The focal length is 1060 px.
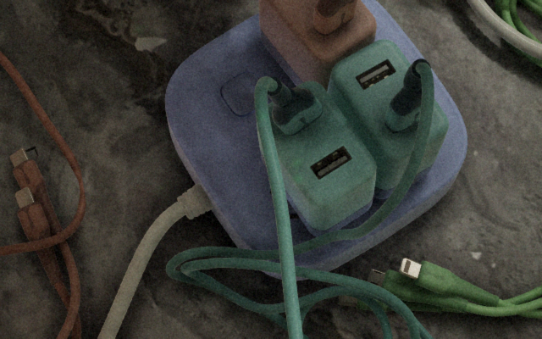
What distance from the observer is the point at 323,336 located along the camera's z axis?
0.405 m

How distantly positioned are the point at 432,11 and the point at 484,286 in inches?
4.65

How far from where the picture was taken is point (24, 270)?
16.22 inches

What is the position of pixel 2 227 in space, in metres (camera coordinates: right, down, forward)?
(-0.105, 0.023, 0.417)

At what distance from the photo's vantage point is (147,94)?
43.5 centimetres

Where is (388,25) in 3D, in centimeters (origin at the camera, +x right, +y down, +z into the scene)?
(4.6, -5.6, 41.2)

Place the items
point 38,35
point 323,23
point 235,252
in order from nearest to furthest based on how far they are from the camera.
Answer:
point 323,23 < point 235,252 < point 38,35

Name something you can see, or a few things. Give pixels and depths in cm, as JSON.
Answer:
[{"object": "teal charging cable", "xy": [417, 73], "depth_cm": 31.4}, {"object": "white power strip cord", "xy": [492, 19], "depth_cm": 43.2}, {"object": "green charging cable", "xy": [423, 285], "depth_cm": 39.6}, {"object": "orange charging cable", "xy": [32, 211], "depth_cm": 40.9}]

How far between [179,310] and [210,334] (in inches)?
0.60

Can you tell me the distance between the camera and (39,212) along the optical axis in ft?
1.342

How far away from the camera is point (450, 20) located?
44.6 centimetres

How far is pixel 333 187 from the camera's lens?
1.122 ft

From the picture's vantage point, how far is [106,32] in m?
0.444

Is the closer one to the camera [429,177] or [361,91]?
[361,91]

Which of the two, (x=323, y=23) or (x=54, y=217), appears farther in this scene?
(x=54, y=217)

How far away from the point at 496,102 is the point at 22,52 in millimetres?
197

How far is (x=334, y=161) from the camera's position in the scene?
354mm

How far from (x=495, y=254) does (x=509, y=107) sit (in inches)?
2.46
